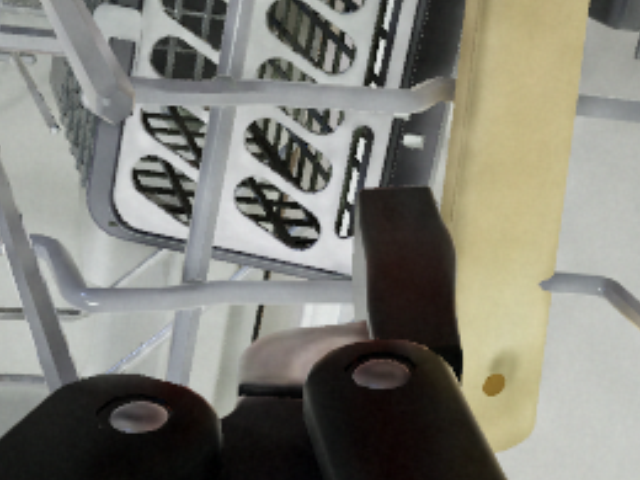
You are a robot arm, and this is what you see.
Which is farther from the spot the photo was taken from, the surface at (363, 104) or the surface at (249, 456)?
The surface at (363, 104) is further away.

Which of the surface at (48, 304) and the surface at (503, 141) is at the greater distance from the camera?
The surface at (503, 141) is farther.

How much is the distance from the surface at (503, 141) to the surface at (48, 304)? Round it.
About 10 centimeters.

Find the distance between the surface at (161, 87) and the camera. Round it.
23 centimeters, roughly.

What depth does the camera see the surface at (183, 316) at? Round it.
Looks like 25 centimeters.

Where along the depth axis is the surface at (419, 33), counting from the camera? Round it.
I'd estimate 41 centimeters.

